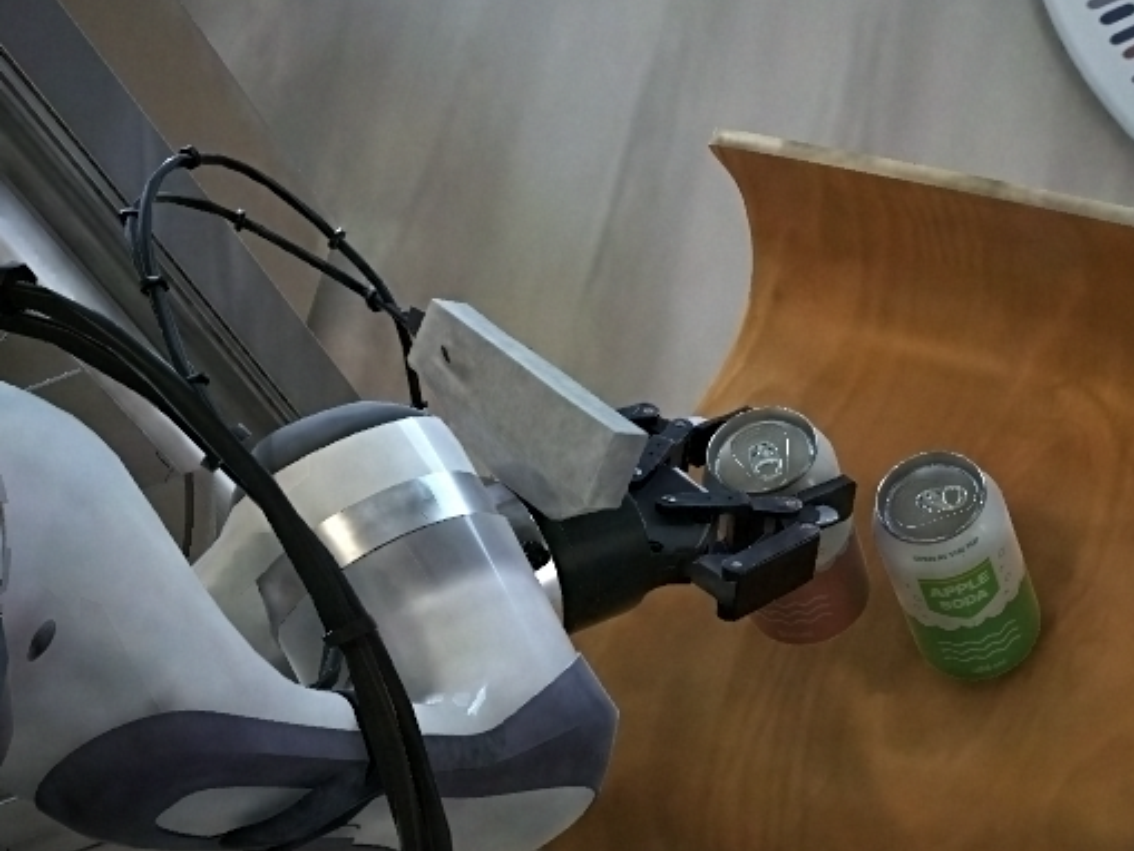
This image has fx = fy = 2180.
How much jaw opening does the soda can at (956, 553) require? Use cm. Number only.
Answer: 6.4
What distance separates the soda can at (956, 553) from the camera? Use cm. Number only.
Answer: 103.4
